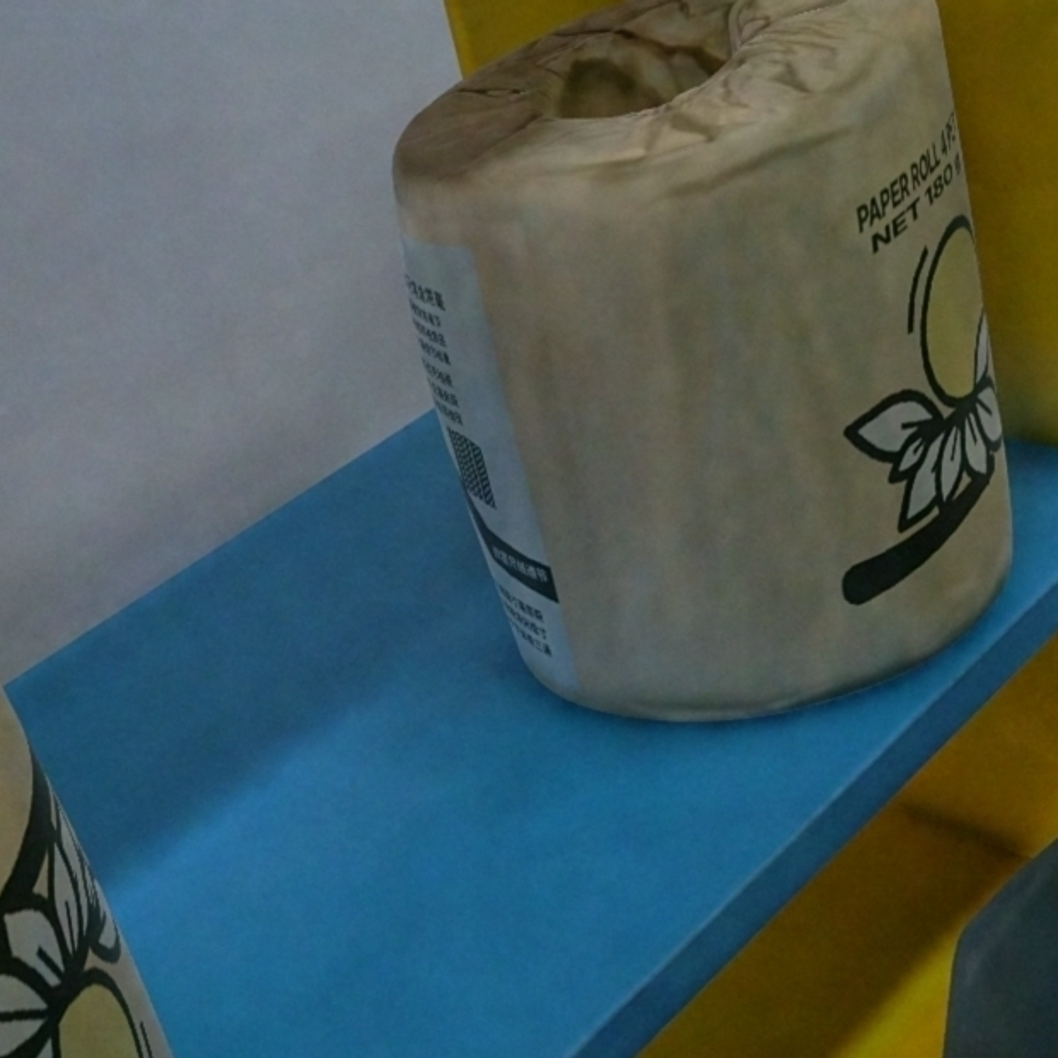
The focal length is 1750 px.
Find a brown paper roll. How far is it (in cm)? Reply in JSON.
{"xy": [659, 263], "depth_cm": 29.1}
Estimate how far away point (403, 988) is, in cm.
30.3
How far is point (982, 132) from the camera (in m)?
0.375
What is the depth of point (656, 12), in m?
0.348
